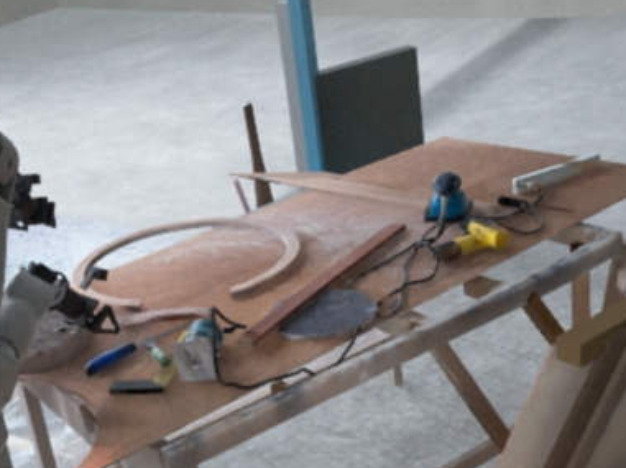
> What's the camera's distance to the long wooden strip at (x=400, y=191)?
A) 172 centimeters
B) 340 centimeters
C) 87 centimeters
B) 340 centimeters
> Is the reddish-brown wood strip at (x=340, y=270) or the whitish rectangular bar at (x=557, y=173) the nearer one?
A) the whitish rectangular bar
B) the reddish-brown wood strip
B) the reddish-brown wood strip
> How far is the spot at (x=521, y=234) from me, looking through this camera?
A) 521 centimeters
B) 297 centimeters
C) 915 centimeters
B) 297 centimeters
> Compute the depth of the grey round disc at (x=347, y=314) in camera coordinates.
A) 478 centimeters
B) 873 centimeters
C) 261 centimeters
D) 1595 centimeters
C) 261 centimeters
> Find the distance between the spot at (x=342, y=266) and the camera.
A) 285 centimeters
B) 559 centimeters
A) 285 centimeters
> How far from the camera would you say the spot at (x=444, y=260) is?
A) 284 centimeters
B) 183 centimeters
A) 284 centimeters
